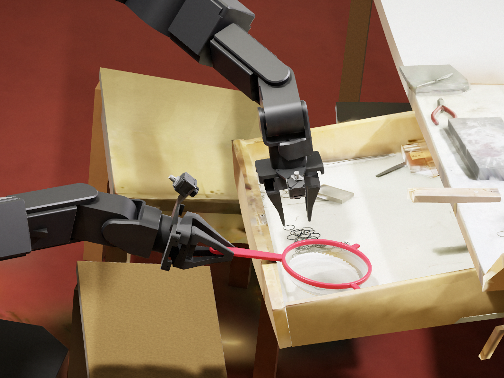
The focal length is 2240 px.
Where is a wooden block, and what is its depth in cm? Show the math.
Location: (479, 197)
Edges: (406, 195), (500, 195)
Size in pixels = 500 − 406 = 94 px
True size ≈ 14.2 cm
Depth = focal length × true size / size in pixels = 2240 × 14.2 / 94 = 338.4 cm
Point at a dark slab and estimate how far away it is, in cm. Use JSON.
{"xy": [490, 144], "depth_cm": 356.1}
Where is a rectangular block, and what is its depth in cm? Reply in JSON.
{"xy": [332, 196], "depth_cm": 368.0}
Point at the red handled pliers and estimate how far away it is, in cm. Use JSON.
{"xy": [451, 112], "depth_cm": 370.3}
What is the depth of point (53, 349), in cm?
389.0
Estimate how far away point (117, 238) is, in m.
3.316
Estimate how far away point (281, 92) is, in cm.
345.1
